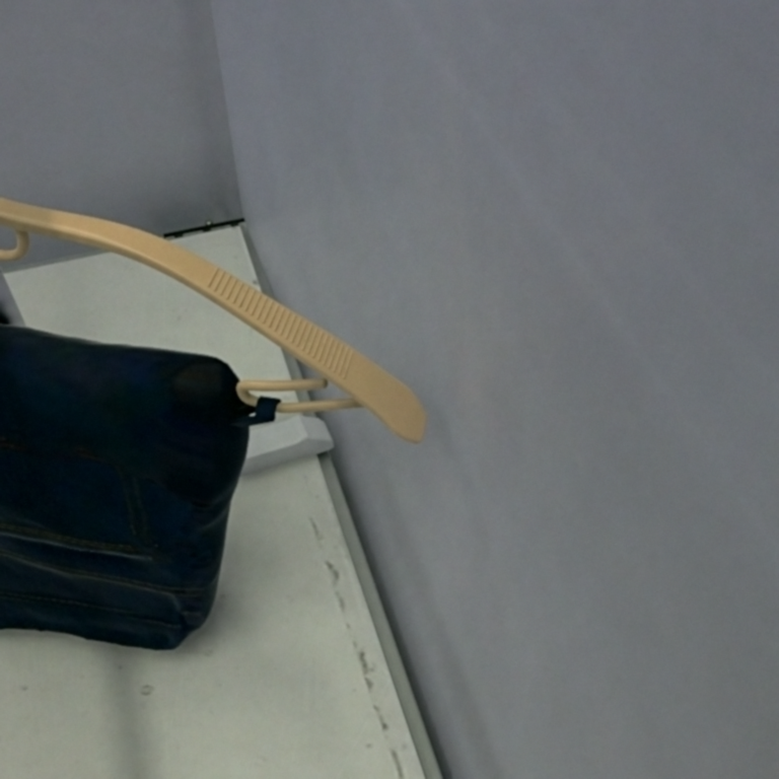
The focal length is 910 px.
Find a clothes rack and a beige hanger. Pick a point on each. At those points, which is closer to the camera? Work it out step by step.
Clothes rack: pixel (282, 446), depth ~ 73.9 cm
Beige hanger: pixel (214, 286), depth ~ 39.8 cm
Depths: 39.8 < 73.9
Closer to the camera: beige hanger
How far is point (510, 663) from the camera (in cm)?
46.2
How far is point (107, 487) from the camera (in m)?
0.488
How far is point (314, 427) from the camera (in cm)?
75.6
